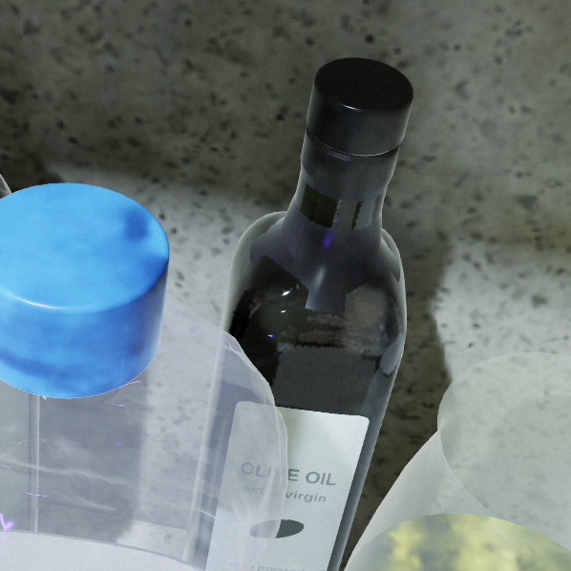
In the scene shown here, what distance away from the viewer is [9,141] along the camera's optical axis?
0.431 metres

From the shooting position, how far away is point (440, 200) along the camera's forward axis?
0.431m

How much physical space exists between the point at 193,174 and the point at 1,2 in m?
0.087

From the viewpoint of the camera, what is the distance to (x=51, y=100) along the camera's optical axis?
0.418 metres

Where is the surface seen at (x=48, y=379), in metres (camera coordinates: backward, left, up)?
(-0.258, 0.049, -0.019)

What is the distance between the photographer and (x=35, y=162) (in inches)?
17.15

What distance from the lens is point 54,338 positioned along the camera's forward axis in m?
0.251

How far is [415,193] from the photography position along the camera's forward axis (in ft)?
1.409

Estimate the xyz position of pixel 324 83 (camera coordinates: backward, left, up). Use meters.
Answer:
(-0.335, -0.010, 0.053)

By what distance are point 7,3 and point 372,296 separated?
0.492 ft

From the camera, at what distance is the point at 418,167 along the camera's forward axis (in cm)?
42.3

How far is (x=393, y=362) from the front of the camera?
374 millimetres

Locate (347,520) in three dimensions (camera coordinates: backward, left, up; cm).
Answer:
(-42.2, -2.0, -7.7)

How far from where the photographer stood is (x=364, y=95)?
0.333m

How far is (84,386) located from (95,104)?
178 mm

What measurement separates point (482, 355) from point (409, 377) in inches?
1.15
